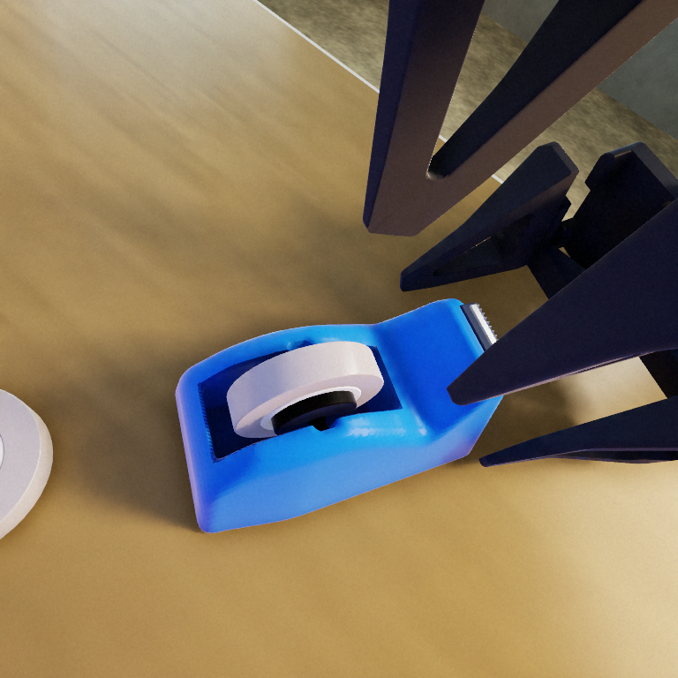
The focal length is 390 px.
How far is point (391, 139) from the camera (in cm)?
6.2
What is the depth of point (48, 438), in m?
0.121
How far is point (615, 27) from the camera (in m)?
0.060
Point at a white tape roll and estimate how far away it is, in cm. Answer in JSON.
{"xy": [253, 410], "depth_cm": 9.7}
